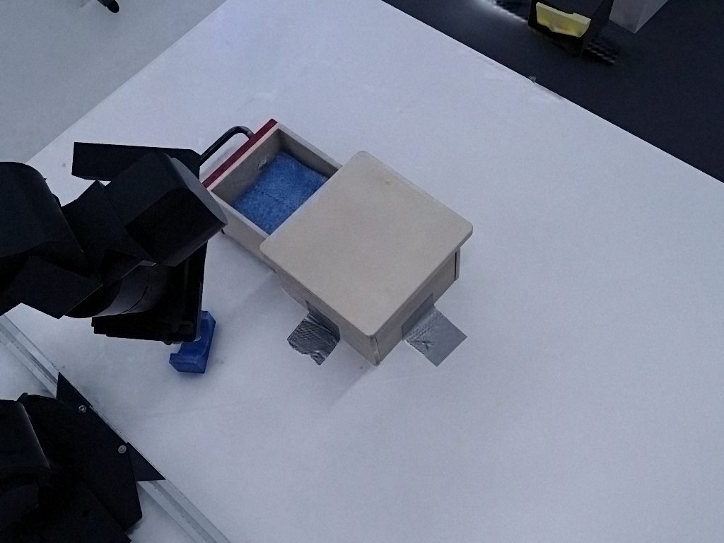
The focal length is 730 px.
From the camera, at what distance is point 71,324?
80.2 cm

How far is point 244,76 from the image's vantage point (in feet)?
3.09

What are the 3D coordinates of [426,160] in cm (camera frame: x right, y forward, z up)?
(7.6, 85.4, 13.0)

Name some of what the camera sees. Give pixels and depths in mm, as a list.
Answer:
- wooden drawer box (345, 236): 697 mm

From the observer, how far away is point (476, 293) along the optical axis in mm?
772

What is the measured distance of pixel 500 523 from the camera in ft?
2.19

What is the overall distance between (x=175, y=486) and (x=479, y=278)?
374 millimetres

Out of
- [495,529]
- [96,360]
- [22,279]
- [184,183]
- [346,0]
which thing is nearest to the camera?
[22,279]

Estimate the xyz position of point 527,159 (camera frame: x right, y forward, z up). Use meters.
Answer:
(0.192, 0.842, 0.130)

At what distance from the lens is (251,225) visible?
733 mm

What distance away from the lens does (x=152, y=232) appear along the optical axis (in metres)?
0.47

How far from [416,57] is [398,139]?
0.13m

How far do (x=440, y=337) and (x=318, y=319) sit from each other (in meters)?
0.13

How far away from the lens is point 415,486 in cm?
68.8

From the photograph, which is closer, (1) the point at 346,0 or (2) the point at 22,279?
(2) the point at 22,279

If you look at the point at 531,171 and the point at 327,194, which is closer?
the point at 327,194

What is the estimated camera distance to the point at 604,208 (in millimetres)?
803

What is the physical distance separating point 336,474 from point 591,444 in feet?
0.80
